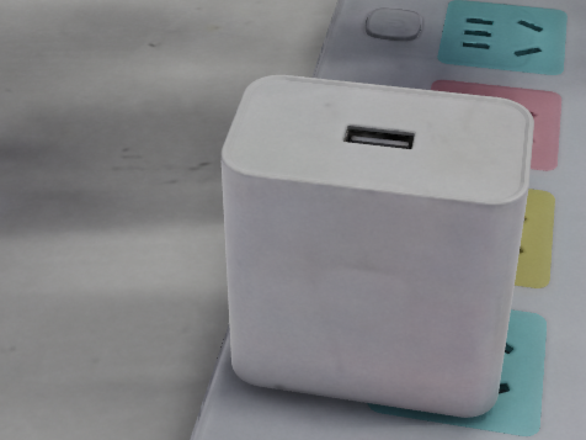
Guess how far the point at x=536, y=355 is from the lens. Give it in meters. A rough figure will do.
It's 0.26 m away.

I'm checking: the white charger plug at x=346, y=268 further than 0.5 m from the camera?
No.

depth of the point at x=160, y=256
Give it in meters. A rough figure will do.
0.33 m from the camera.

